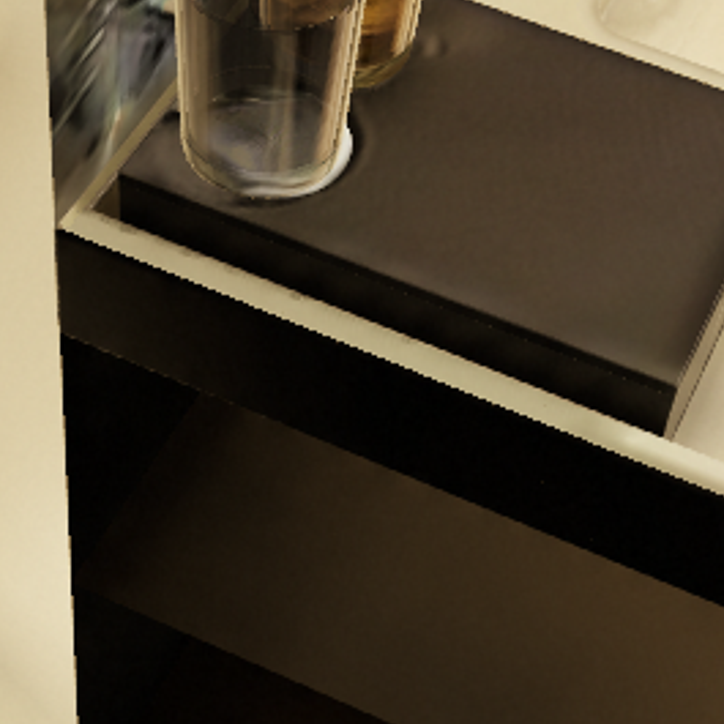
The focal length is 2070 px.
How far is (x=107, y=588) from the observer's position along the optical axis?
1079 mm

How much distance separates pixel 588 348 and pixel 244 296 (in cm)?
14.5

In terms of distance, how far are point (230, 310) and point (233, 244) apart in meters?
0.03

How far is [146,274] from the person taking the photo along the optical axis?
87.0cm

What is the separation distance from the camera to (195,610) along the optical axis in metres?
1.07

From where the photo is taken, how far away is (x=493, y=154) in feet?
2.94

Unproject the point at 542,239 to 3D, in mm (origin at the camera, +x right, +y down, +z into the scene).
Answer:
(75, -51, 865)

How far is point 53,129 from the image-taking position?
33.02 inches

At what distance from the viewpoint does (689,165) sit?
0.90m

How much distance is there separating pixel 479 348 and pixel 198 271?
0.402 feet

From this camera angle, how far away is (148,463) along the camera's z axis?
1.13m

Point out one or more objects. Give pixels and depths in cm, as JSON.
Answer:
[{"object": "drinking glass", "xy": [266, 107], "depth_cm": 82.0}]

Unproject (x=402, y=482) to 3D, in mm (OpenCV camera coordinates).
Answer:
(23, 66, 1139)

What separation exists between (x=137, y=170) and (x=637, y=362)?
0.736 feet

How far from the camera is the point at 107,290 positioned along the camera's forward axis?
35.03 inches
